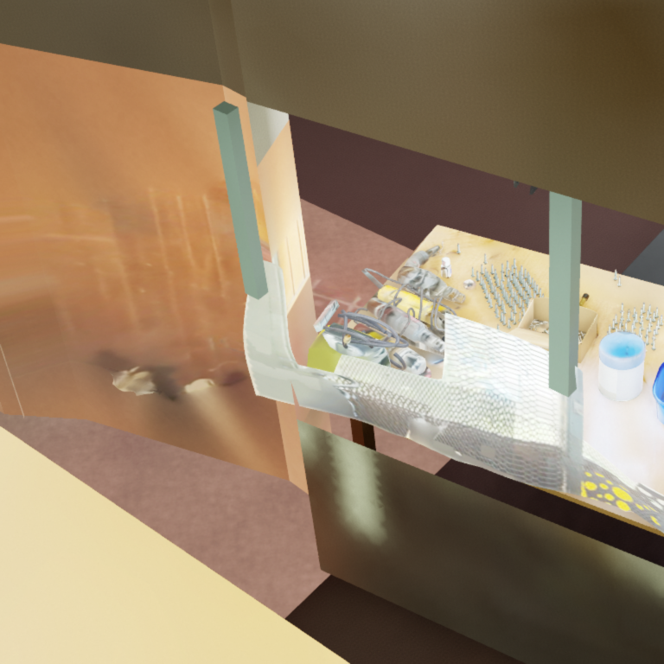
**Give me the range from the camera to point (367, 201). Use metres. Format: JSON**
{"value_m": 6.30}

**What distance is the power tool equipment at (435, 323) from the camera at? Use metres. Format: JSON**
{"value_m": 4.42}

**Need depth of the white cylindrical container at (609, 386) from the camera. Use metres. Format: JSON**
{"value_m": 4.22}

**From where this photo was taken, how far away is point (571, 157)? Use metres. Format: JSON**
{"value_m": 3.12}

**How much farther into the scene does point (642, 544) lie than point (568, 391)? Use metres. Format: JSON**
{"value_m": 1.14}

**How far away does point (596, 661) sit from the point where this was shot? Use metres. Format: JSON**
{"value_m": 4.25}

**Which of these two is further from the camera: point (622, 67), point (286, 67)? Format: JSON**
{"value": "point (286, 67)"}

